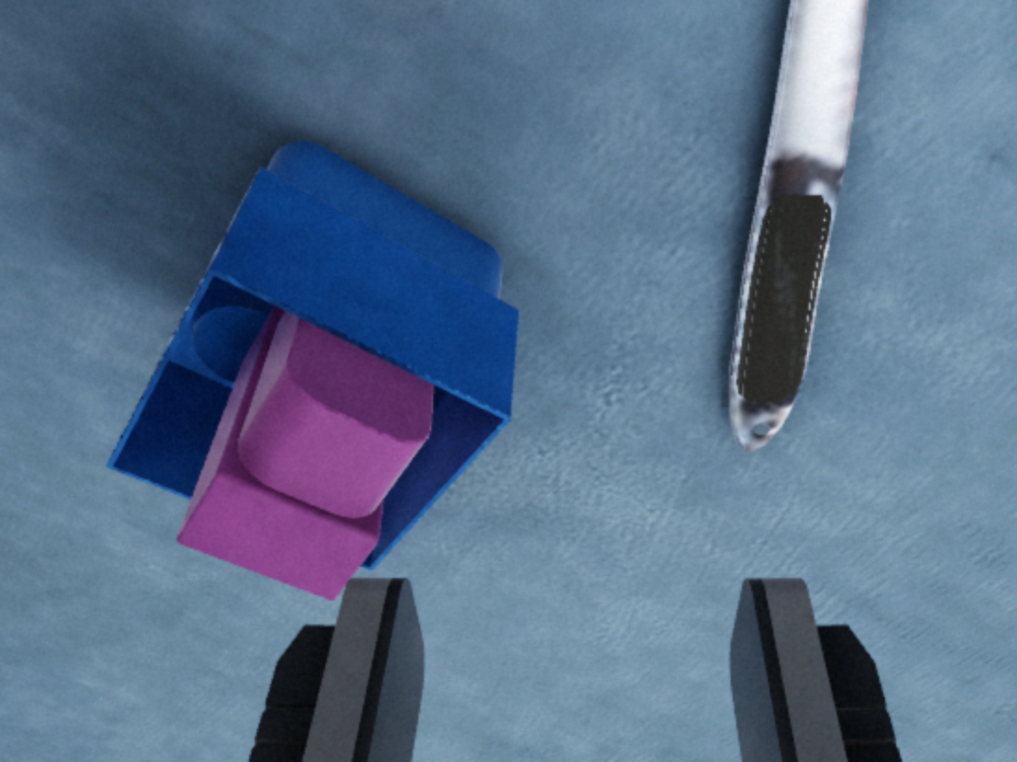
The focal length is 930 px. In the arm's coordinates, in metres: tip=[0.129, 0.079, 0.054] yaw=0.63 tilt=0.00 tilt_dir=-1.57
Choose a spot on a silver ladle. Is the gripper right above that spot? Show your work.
Silver ladle: at (828, 32)
Going straight down, the gripper lands at: (580, 148)
Offset right in the image ≈ 0.048 m
Offset up in the image ≈ 0.029 m
Image right, in the arm's axes = (cos(yaw), sin(yaw)) = (cos(0.63), sin(0.63)) = (0.808, 0.589)
Image up, in the arm's axes = (-sin(yaw), cos(yaw)) = (-0.589, 0.808)
Move = offset right · image right + offset up · image up = 0.048 · (0.808, 0.589) + 0.029 · (-0.589, 0.808) = (0.022, 0.052) m
Goal = tip + move = (0.129, 0.079) + (0.022, 0.052) = (0.151, 0.131) m
Distance to move = √(0.022² + 0.052²) = 0.056 m
Lined up (within 0.02 m)? 0.056 ≥ 0.02, so no
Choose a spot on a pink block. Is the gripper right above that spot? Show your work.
Pink block: at (289, 463)
Going straight down, the gripper lands at: (580, 148)
Offset right in the image ≈ -0.050 m
Offset up in the image ≈ -0.016 m
Image right, in the arm's axes = (cos(yaw), sin(yaw)) = (cos(0.63), sin(0.63)) = (0.808, 0.589)
Image up, in the arm's axes = (-sin(yaw), cos(yaw)) = (-0.589, 0.808)
Move = offset right · image right + offset up · image up = -0.050 · (0.808, 0.589) + (-0.016) · (-0.589, 0.808) = (-0.031, -0.042) m
Goal = tip + move = (0.129, 0.079) + (-0.031, -0.042) = (0.098, 0.037) m
Distance to move = √((-0.031)² + (-0.042)²) = 0.052 m
Lined up (within 0.02 m)? 0.052 ≥ 0.02, so no
